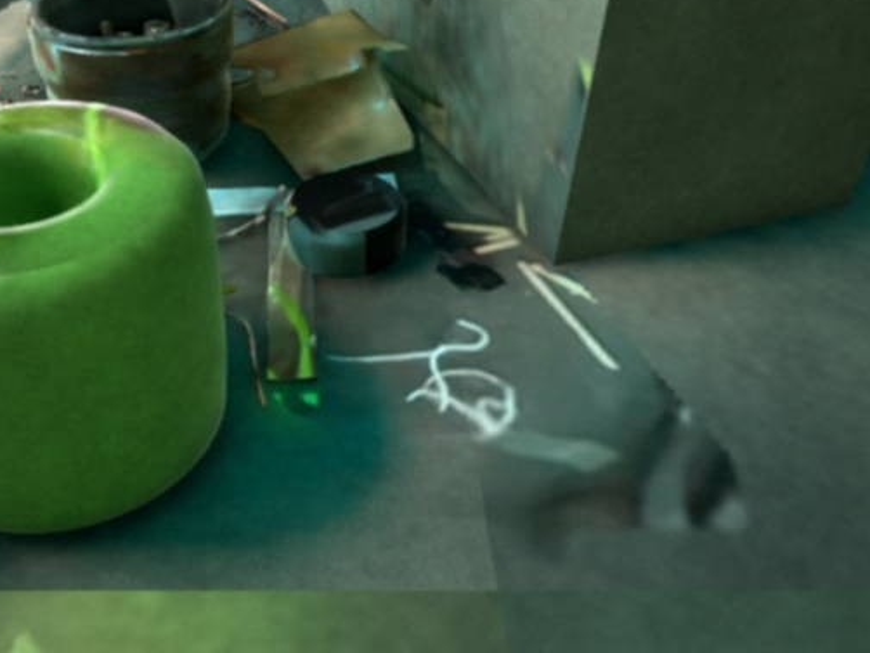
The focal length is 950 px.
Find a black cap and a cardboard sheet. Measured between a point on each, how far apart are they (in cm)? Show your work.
Black cap: at (318, 238), depth ~ 39.4 cm
Cardboard sheet: at (304, 109), depth ~ 49.4 cm
Difference in the image plane ~ 7.2 cm
Depth difference = 49.4 - 39.4 = 10.0 cm
Straight-line distance = sqrt(difference in the image plane**2 + depth difference**2) = sqrt(7.2**2 + 10.0**2) = 12.3 cm
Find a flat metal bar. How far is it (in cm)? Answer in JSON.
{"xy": [290, 349], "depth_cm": 36.7}
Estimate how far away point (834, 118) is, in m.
0.415
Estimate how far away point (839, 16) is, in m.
0.382
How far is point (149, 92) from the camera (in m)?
0.432
